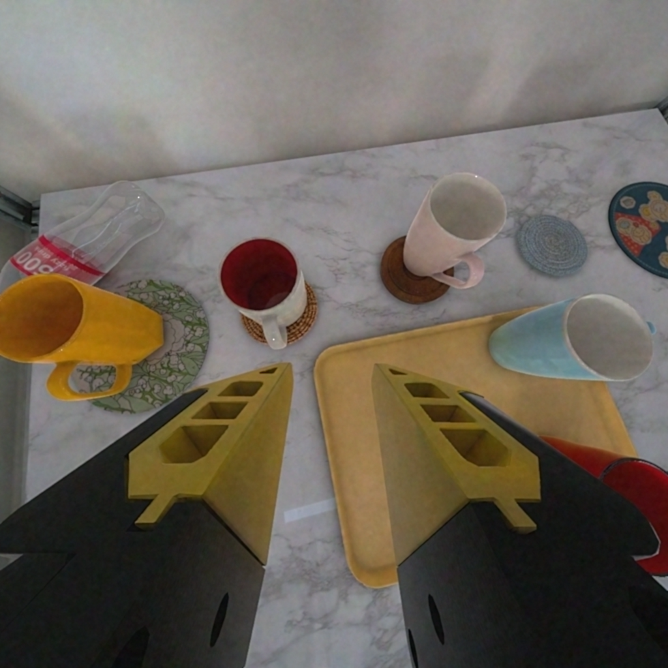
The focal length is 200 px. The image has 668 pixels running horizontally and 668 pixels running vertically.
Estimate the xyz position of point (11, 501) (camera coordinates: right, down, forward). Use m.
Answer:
(-0.429, 0.224, 0.268)

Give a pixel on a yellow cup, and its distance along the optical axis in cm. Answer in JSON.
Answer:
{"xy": [109, 325], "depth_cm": 19.8}

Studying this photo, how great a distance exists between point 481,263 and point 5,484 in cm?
64.6

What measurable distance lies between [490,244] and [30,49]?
57.9 centimetres

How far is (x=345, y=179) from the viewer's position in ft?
1.095

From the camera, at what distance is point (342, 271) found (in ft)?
0.995

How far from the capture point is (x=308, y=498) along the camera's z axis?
0.247m

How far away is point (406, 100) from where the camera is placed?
1.008 feet

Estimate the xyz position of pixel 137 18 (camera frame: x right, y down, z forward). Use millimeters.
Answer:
(-191, -307, 196)

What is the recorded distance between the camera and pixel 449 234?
19.5 cm

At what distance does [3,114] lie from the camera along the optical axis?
0.769 ft

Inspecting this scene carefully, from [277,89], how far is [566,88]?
483 mm

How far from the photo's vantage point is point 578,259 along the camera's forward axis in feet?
1.025

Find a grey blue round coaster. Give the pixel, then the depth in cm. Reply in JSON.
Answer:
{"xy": [558, 257], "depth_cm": 31.2}

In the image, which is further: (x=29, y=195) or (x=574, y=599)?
(x=29, y=195)

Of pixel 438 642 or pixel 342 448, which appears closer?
pixel 438 642

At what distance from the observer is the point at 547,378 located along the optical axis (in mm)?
279

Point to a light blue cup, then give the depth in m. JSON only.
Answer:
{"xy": [561, 328], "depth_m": 0.186}

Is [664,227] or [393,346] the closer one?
[393,346]

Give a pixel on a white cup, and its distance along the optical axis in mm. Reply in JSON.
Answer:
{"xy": [257, 265], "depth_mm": 255}

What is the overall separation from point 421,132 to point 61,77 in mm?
477
